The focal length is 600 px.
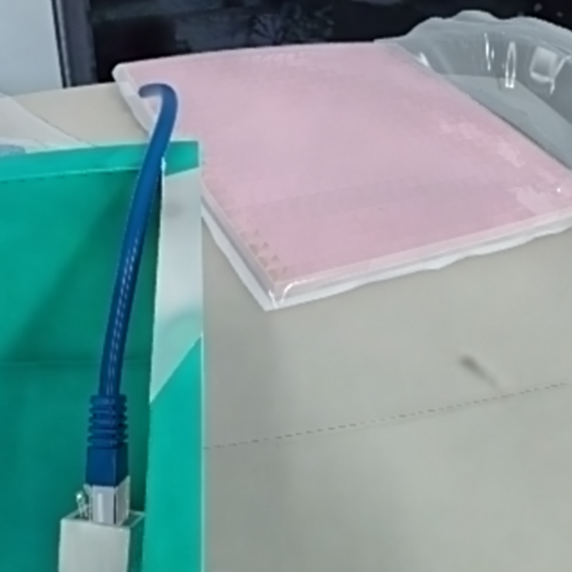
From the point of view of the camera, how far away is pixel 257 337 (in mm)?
302

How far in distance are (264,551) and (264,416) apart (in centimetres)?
6.6

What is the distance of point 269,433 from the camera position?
10.23 inches

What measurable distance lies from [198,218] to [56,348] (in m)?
0.088

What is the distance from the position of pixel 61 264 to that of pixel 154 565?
0.111 m

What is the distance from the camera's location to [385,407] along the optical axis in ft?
0.915

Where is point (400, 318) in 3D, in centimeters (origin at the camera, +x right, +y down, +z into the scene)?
(6.3, 1.7, 32.5)

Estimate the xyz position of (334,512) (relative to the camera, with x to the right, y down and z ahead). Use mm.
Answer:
(22, 92, 235)

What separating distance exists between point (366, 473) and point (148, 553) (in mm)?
185

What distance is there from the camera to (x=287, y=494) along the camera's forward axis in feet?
0.781

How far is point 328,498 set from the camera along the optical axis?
9.42 inches

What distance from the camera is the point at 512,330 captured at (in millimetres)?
330

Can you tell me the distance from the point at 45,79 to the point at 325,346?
0.613m

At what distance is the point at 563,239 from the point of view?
1.341 feet

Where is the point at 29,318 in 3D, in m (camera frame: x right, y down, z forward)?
(-0.082, 0.009, 0.179)

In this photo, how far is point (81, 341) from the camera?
0.620ft

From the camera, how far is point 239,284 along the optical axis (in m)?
0.330
